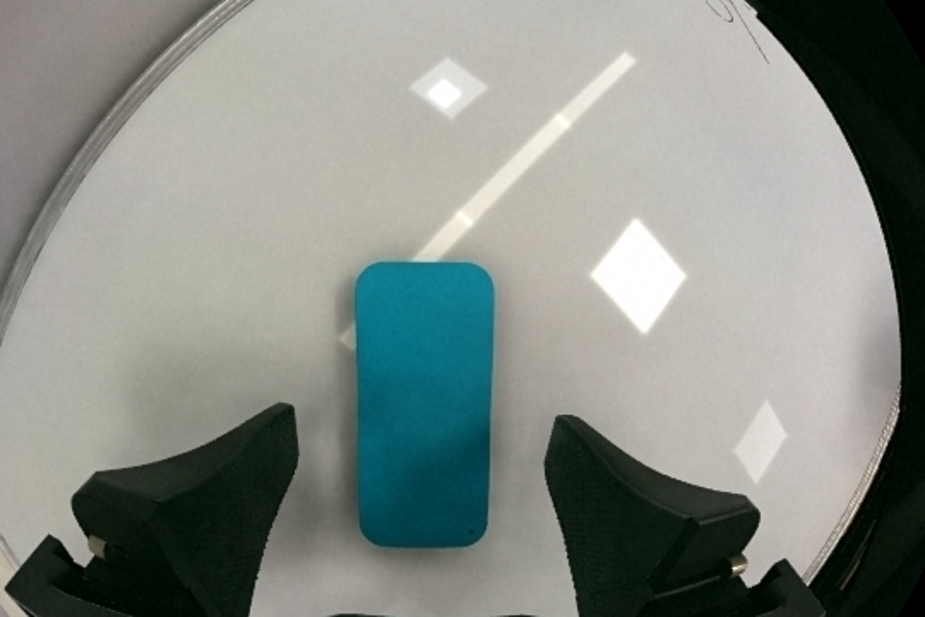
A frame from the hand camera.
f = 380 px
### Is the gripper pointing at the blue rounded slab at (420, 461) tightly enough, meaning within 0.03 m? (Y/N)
Y

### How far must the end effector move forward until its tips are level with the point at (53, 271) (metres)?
Around 0.05 m to go.

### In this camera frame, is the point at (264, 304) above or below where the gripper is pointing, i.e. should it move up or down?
In the picture, up.

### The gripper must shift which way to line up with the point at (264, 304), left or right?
Easy: left.

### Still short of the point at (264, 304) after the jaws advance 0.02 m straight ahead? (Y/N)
Y

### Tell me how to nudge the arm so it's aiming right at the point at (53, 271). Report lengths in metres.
I'd say 0.22 m left and 0.05 m up.

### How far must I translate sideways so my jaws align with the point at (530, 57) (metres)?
0.05 m right, approximately.

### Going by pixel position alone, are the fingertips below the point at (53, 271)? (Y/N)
Y.

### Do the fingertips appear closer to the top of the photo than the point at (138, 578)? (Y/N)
Y.

